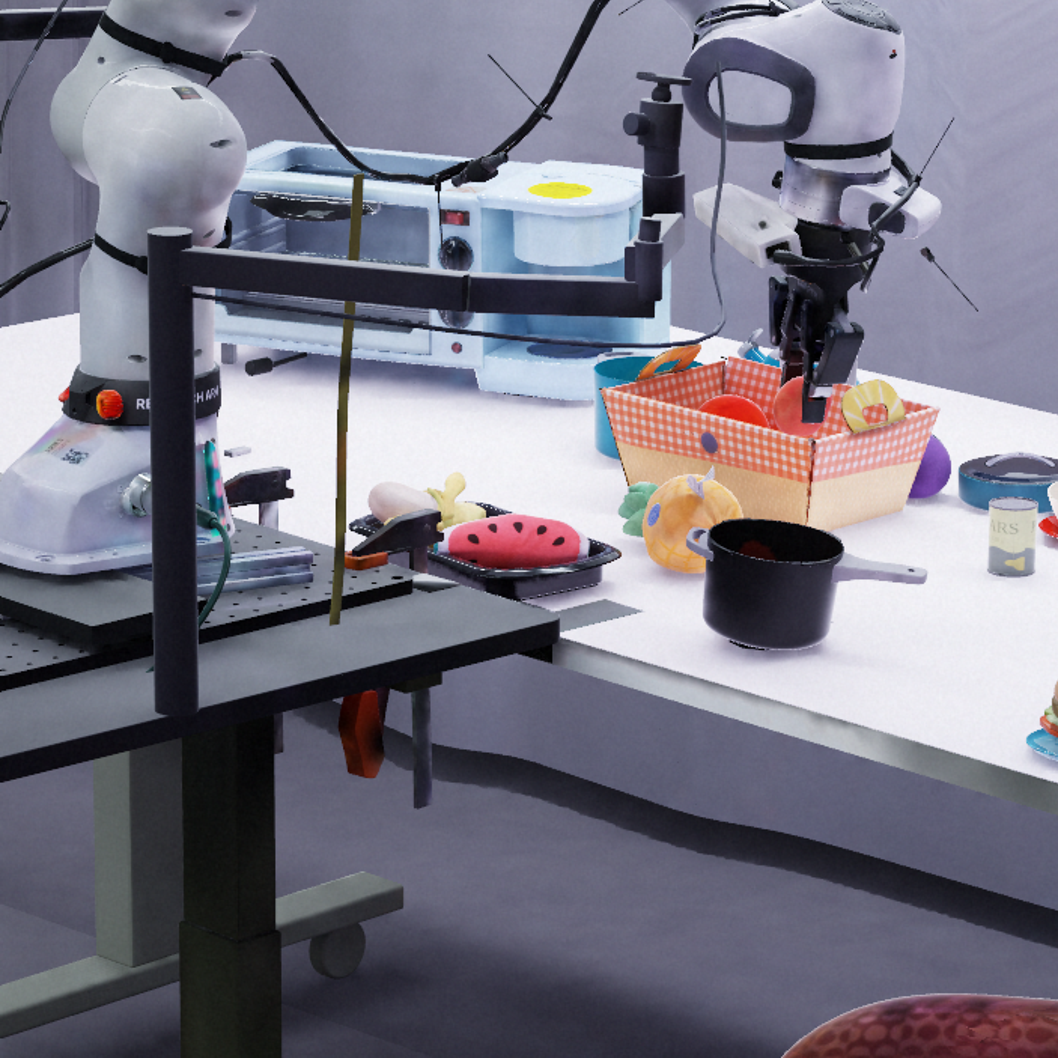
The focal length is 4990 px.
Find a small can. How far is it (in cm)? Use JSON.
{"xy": [1021, 519], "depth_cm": 435.8}
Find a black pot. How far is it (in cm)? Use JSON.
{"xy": [750, 574], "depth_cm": 409.3}
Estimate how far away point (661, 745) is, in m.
6.01
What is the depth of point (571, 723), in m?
6.12
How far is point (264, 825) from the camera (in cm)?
424.4
